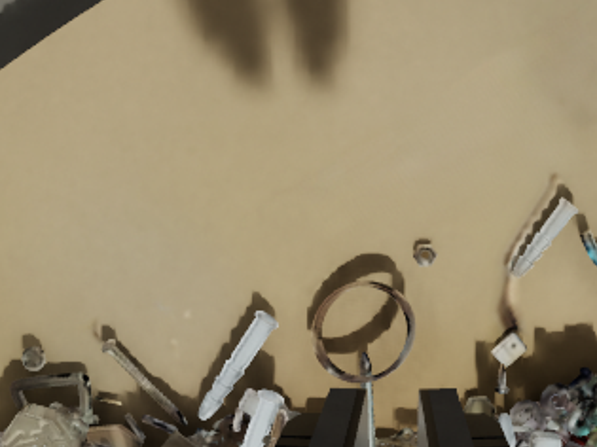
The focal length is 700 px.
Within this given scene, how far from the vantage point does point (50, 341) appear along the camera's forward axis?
0.213m

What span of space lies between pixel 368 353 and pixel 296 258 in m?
0.034

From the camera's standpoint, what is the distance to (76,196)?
206 mm

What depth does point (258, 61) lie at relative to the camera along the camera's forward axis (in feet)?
0.630

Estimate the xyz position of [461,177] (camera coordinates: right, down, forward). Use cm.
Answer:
(4.4, -1.3, 18.5)

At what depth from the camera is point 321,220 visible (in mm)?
193

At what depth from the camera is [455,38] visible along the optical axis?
18.2 centimetres

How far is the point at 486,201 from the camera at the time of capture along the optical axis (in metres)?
0.185

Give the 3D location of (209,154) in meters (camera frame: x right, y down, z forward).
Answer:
(-0.026, -0.020, 0.197)

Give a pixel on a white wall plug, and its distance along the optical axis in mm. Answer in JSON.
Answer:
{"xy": [273, 398], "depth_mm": 194}

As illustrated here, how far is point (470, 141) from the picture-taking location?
18.4 centimetres

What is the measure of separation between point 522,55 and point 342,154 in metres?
0.057

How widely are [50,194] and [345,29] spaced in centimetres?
10.2

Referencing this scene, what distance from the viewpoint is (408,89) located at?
7.30 inches

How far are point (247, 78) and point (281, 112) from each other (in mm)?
14
